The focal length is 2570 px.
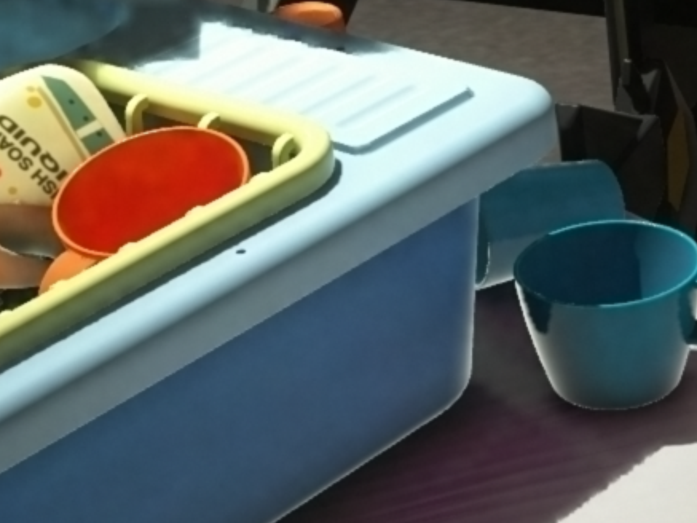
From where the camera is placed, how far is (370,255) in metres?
0.717

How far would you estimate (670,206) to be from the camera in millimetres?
1250

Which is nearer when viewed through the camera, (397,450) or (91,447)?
(91,447)

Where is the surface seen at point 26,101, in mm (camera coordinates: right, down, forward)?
(-95, -47, 762)

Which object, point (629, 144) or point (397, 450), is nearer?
point (397, 450)

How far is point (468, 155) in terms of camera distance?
0.739 metres

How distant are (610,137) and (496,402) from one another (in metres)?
0.409

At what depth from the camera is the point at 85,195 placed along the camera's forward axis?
75.3cm

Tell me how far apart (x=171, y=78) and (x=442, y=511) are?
163mm

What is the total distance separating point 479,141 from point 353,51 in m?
0.083

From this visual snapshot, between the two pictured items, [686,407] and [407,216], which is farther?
[686,407]

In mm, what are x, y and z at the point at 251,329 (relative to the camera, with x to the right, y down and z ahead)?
(-27, 19, 706)

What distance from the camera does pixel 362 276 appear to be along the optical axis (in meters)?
0.735

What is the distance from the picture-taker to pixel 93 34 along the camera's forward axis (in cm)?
89.1

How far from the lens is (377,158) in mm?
737

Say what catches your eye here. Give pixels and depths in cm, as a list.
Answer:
- blue mug (640, 319): 76.3 cm

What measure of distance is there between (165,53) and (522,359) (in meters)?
0.150

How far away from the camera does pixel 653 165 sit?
1.227 m
